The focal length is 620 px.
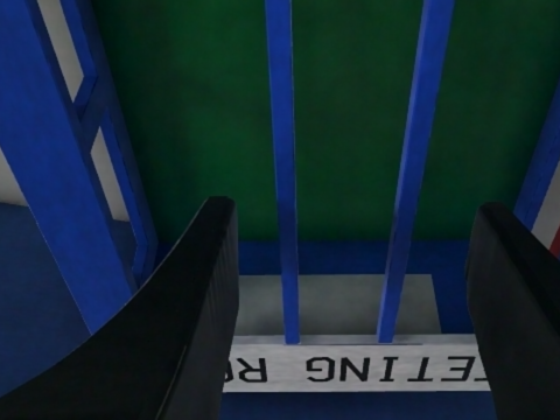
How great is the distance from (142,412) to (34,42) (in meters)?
0.07

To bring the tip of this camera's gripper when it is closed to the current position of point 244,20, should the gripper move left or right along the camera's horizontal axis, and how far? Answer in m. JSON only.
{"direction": "left", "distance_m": 0.025}

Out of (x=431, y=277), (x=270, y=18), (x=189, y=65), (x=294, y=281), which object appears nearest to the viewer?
(x=270, y=18)

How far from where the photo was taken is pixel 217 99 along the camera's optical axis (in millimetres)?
183

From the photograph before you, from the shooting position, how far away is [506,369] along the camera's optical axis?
4.41 inches

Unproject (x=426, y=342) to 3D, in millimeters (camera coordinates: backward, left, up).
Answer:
(-171, -41, -37)

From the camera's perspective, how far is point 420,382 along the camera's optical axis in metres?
0.19

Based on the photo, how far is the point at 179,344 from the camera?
8.8 cm

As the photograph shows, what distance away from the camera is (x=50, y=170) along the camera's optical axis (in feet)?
0.41

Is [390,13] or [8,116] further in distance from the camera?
[390,13]

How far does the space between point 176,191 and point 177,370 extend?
0.13 m

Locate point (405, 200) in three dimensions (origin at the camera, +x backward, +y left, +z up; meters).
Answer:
(-0.129, -0.026, 0.002)

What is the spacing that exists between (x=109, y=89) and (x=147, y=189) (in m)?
0.04

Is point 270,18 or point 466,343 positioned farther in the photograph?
point 466,343

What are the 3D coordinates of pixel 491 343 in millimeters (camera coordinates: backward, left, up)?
(-119, -41, -26)

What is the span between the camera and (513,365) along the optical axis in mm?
108

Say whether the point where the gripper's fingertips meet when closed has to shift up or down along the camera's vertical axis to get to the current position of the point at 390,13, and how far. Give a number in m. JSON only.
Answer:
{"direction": "up", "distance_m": 0.057}

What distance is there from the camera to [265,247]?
0.747ft

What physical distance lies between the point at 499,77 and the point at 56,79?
0.399 feet

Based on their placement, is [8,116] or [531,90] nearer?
[8,116]

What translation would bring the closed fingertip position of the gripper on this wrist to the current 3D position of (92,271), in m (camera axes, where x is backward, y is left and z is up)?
(-0.012, 0.060, -0.009)

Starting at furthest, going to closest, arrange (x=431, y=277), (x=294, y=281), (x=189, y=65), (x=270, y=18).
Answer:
(x=431, y=277) → (x=189, y=65) → (x=294, y=281) → (x=270, y=18)

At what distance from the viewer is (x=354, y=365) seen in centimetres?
18.0

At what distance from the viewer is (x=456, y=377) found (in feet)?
0.60

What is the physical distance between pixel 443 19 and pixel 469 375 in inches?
4.72

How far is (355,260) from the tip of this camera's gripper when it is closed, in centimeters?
8.5
